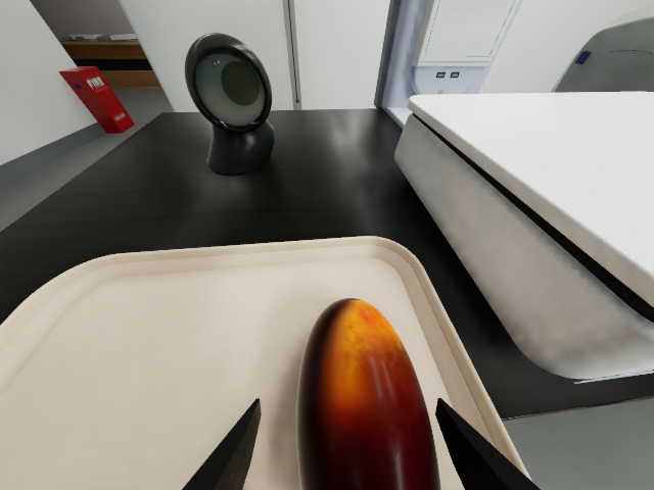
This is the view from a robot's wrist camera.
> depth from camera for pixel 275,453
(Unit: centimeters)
The camera is 11.4 cm from pixel 275,453.
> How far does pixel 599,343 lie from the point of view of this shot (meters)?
It's roughly 0.097 m from the lens.
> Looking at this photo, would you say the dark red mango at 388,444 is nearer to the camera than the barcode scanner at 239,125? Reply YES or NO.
YES.
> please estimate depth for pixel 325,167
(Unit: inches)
Estimated at 13.2 in.
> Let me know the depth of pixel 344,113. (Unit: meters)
0.520 m from the camera.
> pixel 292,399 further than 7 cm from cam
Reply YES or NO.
YES.
